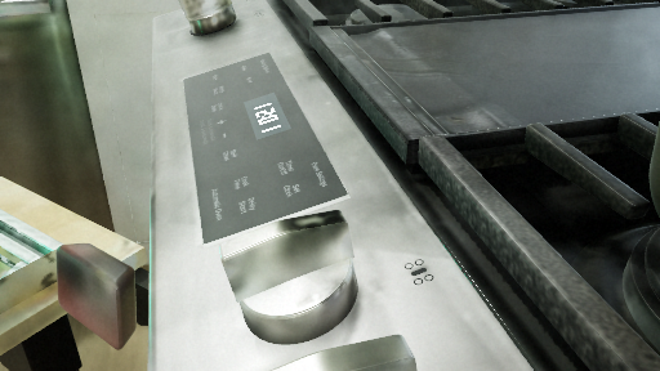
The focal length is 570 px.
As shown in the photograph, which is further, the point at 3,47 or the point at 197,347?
the point at 3,47

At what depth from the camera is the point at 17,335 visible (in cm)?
49.6

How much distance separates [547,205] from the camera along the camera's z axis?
0.342 metres

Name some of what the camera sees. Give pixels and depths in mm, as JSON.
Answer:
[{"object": "range knob", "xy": [289, 295], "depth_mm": 224}, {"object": "black stovetop grate", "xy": [507, 241], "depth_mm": 224}]

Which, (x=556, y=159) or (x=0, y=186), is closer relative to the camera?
(x=556, y=159)

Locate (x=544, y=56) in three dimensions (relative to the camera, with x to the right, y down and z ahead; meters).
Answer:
(0.164, -0.099, 0.438)

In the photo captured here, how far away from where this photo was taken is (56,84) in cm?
123.2

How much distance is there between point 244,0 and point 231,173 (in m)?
0.396

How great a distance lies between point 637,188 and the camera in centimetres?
35.9

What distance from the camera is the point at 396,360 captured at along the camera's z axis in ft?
0.535

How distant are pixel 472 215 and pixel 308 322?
0.284ft

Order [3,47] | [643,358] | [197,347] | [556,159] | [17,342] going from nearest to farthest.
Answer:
[643,358], [197,347], [556,159], [17,342], [3,47]

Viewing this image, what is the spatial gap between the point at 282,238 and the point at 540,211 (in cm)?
18.4

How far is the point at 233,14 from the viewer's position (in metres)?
0.609

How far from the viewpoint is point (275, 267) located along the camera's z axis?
225 mm

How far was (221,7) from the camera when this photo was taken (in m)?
0.603

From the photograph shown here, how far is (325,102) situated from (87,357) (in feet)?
4.110

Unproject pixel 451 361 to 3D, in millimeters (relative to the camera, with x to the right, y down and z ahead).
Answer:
(43, 62, 202)
